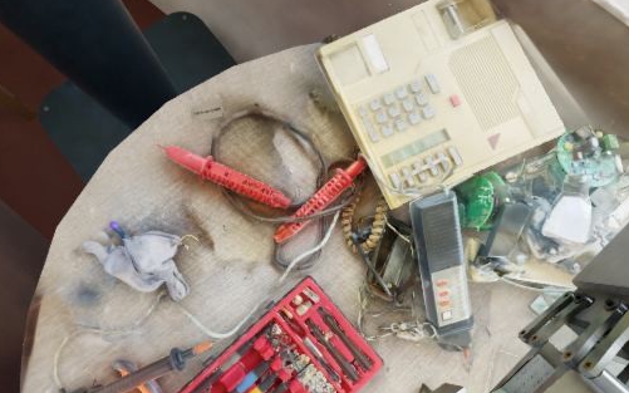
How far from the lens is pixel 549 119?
0.404 metres

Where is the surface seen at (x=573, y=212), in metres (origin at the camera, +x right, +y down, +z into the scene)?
(0.268, 0.017, 0.369)

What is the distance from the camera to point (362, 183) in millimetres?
452

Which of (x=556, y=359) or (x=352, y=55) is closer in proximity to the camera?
(x=556, y=359)

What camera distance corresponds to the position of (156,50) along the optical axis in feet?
3.211

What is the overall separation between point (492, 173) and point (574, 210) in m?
0.087

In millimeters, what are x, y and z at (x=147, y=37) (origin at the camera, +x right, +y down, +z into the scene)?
(-478, -455, 983)

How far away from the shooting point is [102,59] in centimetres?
53.1

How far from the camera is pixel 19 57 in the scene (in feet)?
3.953

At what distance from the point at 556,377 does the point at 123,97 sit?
720mm

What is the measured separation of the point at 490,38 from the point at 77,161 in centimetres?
97.6

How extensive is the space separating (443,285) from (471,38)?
0.293m

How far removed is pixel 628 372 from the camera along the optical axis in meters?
0.214

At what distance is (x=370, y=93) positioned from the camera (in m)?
0.417

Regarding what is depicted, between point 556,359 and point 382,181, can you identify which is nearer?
point 556,359

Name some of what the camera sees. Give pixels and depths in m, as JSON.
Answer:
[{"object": "beige desk telephone", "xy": [461, 91], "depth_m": 0.414}, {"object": "red tool case", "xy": [311, 381], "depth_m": 0.405}, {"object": "grey cloth", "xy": [145, 253], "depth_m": 0.397}]

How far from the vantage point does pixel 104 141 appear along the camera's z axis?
0.921 meters

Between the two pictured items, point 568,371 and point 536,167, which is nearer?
point 568,371
